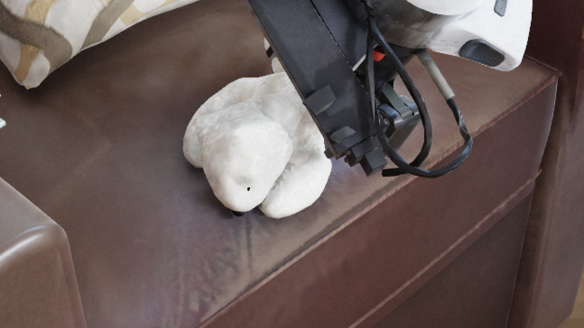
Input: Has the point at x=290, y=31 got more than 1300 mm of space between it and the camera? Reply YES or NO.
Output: NO
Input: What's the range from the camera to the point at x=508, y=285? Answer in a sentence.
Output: Measured from the camera, the point at x=508, y=285 is 1377 mm away.
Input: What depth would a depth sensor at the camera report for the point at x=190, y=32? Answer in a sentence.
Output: Along the camera's viewing axis, the point at x=190, y=32 is 1145 mm out.
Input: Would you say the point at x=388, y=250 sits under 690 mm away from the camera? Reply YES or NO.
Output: NO
